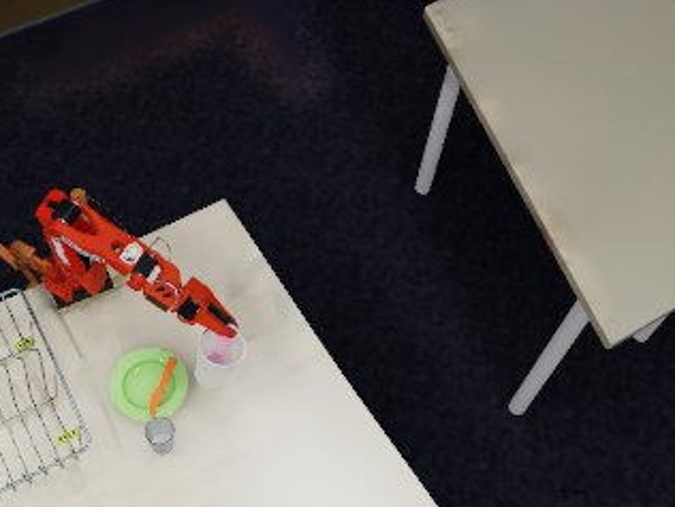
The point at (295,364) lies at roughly 1.67 m from the camera.
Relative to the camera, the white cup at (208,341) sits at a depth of 1.52 m.
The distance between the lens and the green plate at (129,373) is 1.63 m.
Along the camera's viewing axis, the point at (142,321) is 1.69 m out.
